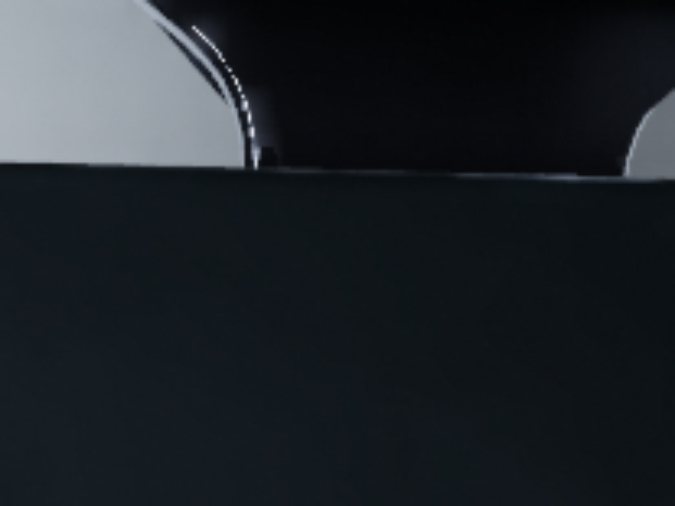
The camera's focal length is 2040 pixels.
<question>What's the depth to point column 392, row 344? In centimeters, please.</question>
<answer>It's roughly 8.3 cm from the lens.</answer>
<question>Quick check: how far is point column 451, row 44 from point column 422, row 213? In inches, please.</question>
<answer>Looks like 0.8 in.</answer>
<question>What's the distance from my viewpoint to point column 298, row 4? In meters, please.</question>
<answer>Somewhere near 0.101 m.</answer>
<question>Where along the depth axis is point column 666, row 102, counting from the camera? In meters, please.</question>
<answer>It's 0.176 m away.</answer>
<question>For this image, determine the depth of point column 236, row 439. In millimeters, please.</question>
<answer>It's 83 mm away.</answer>
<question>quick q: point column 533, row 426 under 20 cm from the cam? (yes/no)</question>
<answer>yes</answer>
